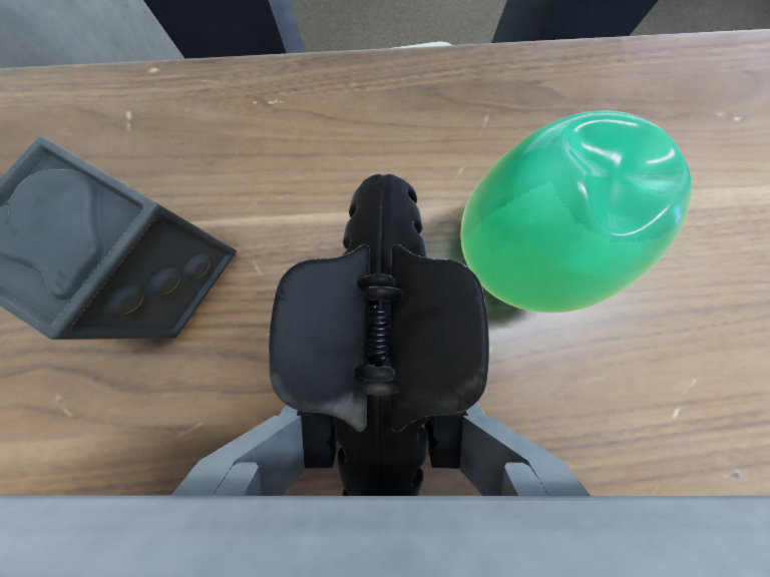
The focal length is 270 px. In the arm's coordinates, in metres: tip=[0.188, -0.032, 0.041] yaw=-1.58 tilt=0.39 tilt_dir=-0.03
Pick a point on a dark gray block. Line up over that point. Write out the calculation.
Dark gray block: at (72, 216)
Where the gripper would land: (382, 383)
Gap right in the picture: about -0.105 m
Gap up in the picture: about 0.063 m
Picture right, in the arm's axes = (cos(yaw), sin(yaw)) = (cos(-1.58), sin(-1.58)) = (-0.009, -1.000)
Picture up, in the arm's axes = (-sin(yaw), cos(yaw)) = (1.000, -0.009)
Move = gap right * picture right + gap up * picture up = -0.105 * (-0.009, -1.000) + 0.063 * (1.000, -0.009) = (0.064, 0.104) m
Goal = tip + move = (0.188, -0.032) + (0.064, 0.104) = (0.252, 0.072) m
Distance to move = sqrt(0.064^2 + 0.104^2) = 0.122 m
Lined up before the move (within 0.02 m)? 0.122 >= 0.02, so no
